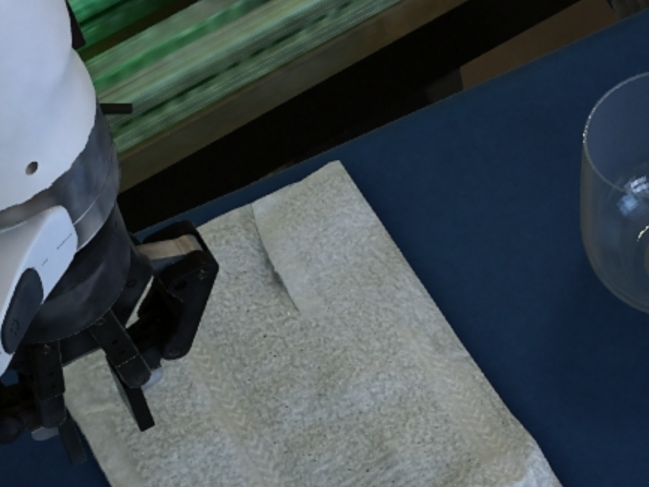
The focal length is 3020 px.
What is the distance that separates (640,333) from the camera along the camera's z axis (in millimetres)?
1380

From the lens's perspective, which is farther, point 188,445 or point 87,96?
point 188,445

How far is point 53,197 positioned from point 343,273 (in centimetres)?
32.0

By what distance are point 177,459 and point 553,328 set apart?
7.19 inches

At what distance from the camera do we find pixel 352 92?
1.674 meters

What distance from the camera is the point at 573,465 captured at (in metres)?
1.343

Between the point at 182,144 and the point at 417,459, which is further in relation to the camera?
the point at 182,144

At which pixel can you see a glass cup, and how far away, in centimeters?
[648, 216], 130.6 centimeters

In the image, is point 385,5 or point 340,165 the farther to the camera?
point 385,5

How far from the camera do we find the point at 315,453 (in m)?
1.354

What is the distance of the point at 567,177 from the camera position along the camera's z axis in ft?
4.719

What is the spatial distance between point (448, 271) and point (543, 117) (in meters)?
0.100

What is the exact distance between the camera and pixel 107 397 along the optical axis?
4.576 ft

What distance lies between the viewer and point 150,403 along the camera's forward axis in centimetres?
138.8

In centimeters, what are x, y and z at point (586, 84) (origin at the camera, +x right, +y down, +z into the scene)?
(12.7, -7.7, 147.1)

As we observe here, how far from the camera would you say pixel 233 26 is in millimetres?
1588

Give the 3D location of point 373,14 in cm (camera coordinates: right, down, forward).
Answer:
(2.7, -12.3, 162.4)

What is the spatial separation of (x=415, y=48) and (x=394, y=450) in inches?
15.40
